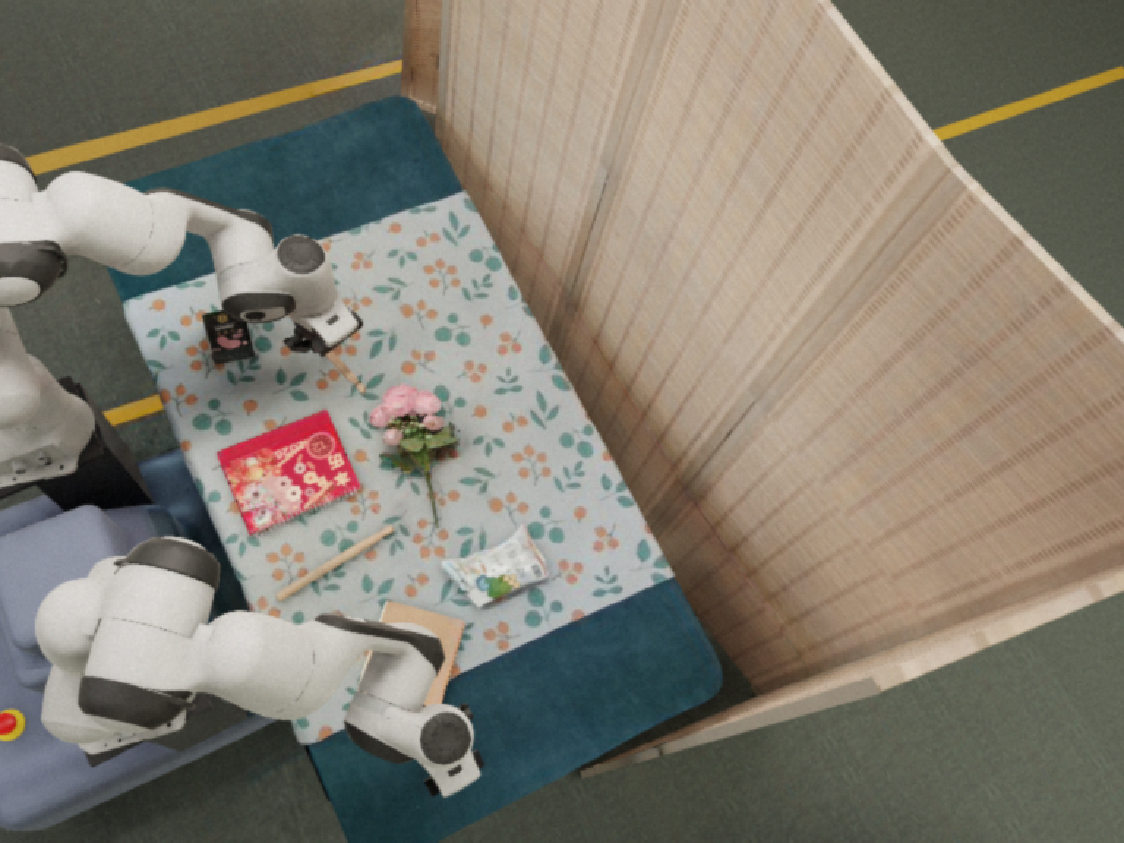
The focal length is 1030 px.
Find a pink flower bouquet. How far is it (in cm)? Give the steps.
Location: (401, 400)
Opposite edges: (399, 469), (455, 424)
Size in pixels = sqrt((455 - 399)^2 + (469 - 424)^2) = 72 px
Actual size ≈ 13.3 cm
Depth = focal length * actual size / size in pixels = 1030 * 13.3 / 72 = 190.3 cm
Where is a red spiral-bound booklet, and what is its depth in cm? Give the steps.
Location: (294, 460)
Opposite edges: (232, 495), (345, 449)
Size in pixels = sqrt((345 - 232)^2 + (495 - 449)^2) = 122 px
Actual size ≈ 21.5 cm
Depth = focal length * actual size / size in pixels = 1030 * 21.5 / 122 = 181.5 cm
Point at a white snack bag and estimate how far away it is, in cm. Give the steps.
Location: (498, 565)
Opposite edges: (459, 586), (536, 548)
Size in pixels = sqrt((536 - 459)^2 + (586 - 548)^2) = 86 px
Actual size ≈ 15.8 cm
Depth = focal length * actual size / size in pixels = 1030 * 15.8 / 86 = 189.2 cm
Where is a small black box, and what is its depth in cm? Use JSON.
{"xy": [234, 334], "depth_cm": 193.7}
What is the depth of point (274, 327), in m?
2.009
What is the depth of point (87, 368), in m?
2.693
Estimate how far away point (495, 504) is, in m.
1.945
